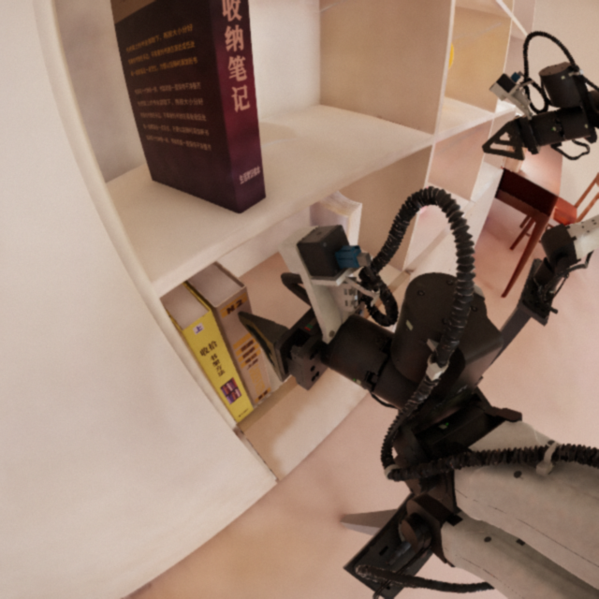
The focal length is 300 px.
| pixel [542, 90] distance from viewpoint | 29.9cm. |
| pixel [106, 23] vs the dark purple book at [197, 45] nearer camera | The dark purple book at [197, 45]. |
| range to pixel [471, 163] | 84.4cm. |
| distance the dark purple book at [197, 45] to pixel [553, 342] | 205.9cm. |
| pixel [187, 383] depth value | 29.3cm. |
